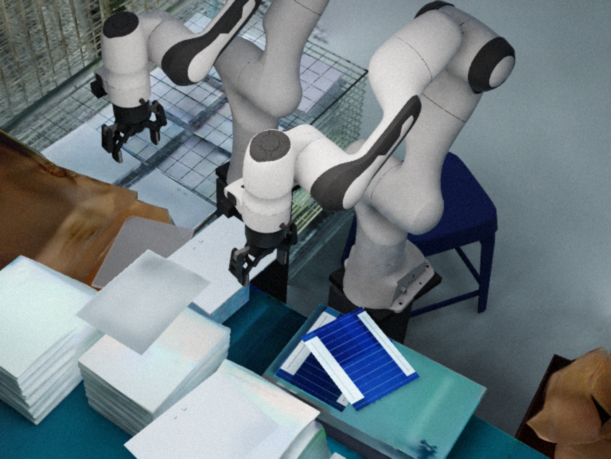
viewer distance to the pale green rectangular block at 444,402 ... 1.96m
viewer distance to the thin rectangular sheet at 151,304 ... 2.01m
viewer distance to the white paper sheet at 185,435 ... 1.82m
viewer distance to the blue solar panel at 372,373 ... 2.00m
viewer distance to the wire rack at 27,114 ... 2.74m
